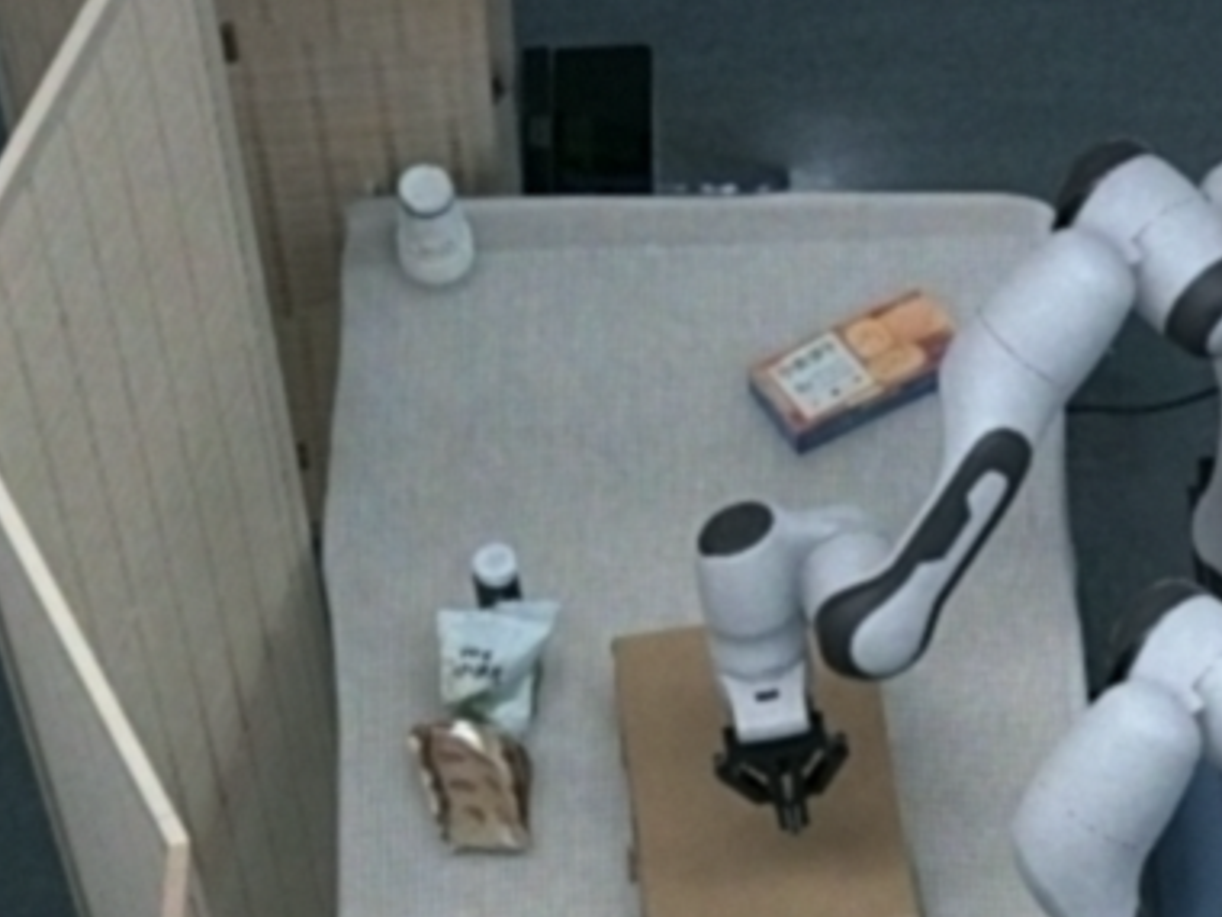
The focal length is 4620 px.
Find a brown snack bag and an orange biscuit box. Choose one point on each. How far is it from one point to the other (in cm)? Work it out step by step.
Brown snack bag: pixel (487, 802), depth ≈ 441.4 cm
Orange biscuit box: pixel (844, 394), depth ≈ 461.8 cm
Difference in the image plane ≈ 53.9 cm
Depth difference = 461.8 - 441.4 = 20.4 cm
Distance = sqrt(difference in the image plane^2 + depth difference^2) = sqrt(53.9^2 + 20.4^2) = 57.6 cm
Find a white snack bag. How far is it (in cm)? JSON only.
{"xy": [493, 638], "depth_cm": 440.6}
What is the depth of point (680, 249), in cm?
474.3
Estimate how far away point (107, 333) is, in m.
3.891
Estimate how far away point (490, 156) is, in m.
4.838
